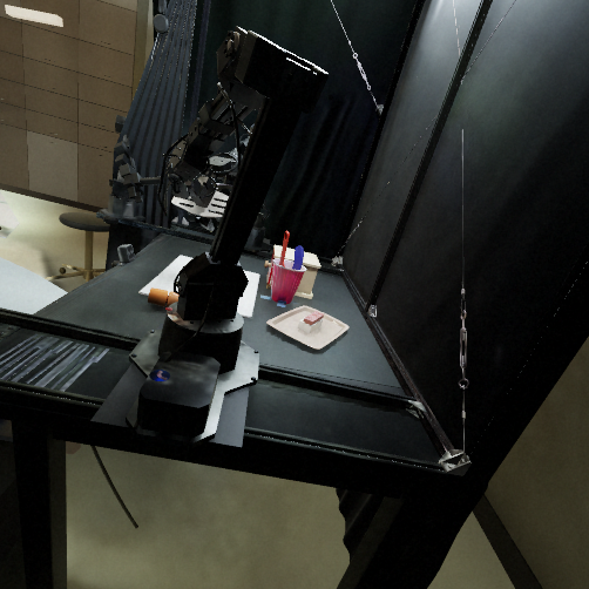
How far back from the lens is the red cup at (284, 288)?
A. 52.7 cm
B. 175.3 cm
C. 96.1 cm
C
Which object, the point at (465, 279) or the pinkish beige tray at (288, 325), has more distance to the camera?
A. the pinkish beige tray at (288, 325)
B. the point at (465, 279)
A
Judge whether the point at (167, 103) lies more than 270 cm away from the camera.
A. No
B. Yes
A
